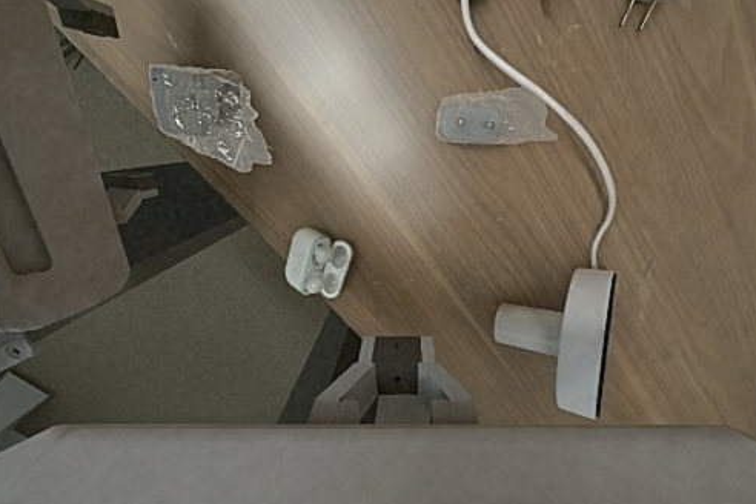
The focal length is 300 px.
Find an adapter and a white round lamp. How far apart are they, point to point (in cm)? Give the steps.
Adapter: at (461, 114), depth ≈ 18.7 cm
White round lamp: at (564, 340), depth ≈ 21.1 cm
Gap in the image plane ≈ 16.6 cm
Depth gap = 21.1 − 18.7 = 2.4 cm
Total distance = √(gap in the image plane² + depth gap²) = √(16.6² + 2.4²) = 16.8 cm
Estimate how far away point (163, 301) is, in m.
1.334
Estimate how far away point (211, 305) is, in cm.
133.7
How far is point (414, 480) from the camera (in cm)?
6.8
